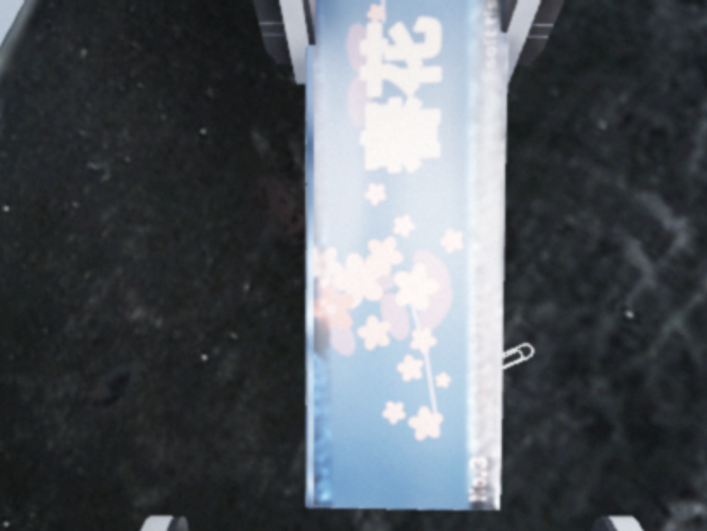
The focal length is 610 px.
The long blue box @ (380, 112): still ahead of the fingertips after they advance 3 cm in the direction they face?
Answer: yep
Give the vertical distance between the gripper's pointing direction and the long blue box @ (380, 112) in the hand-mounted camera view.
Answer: Relative to where the jaws point in the wrist view, the long blue box @ (380, 112) is 8.4 cm up.
